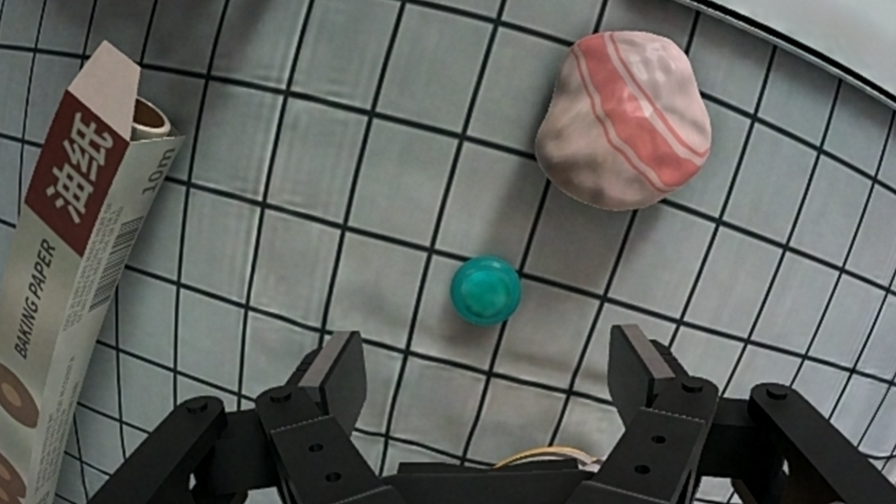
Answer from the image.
Please identify which of the spot at [126, 179] and the small teal disc is closest to the gripper fingertips.
The answer is the small teal disc.
how much do i slide the jaws over and up or down so they're lined up on the long baking paper box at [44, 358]
Go 20.4 cm left and 2.0 cm down.
How far in the gripper's pointing direction does the long baking paper box lie beyond the fingertips?
Around 2.7 cm forward.
